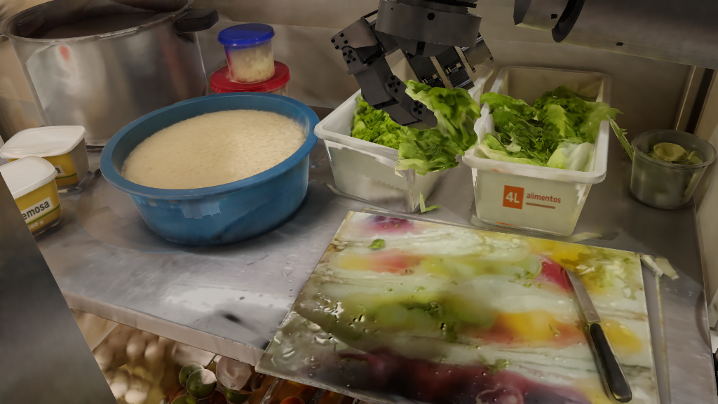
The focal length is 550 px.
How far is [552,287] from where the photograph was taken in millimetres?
676

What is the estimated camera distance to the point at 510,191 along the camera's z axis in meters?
0.741

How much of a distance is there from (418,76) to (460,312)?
284mm

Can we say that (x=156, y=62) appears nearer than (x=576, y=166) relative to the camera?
No

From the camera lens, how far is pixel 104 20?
3.843 feet

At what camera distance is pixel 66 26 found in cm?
115.4

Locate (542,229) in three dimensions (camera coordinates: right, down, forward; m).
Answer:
(0.255, 0.038, 0.764)

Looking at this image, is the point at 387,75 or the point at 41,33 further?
the point at 41,33

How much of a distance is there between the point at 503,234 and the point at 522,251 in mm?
41

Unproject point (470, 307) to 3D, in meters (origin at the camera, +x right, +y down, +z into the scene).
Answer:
(0.134, 0.126, 0.656)

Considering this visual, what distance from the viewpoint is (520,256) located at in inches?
28.57

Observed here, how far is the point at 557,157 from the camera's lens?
0.779 metres

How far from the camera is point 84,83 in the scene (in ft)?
3.152

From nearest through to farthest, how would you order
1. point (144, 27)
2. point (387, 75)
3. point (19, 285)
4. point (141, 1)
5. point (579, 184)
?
point (19, 285) → point (387, 75) → point (579, 184) → point (144, 27) → point (141, 1)

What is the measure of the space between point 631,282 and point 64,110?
964 millimetres

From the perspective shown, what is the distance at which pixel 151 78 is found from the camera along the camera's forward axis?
1.000 m

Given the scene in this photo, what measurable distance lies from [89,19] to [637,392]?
122.1 centimetres
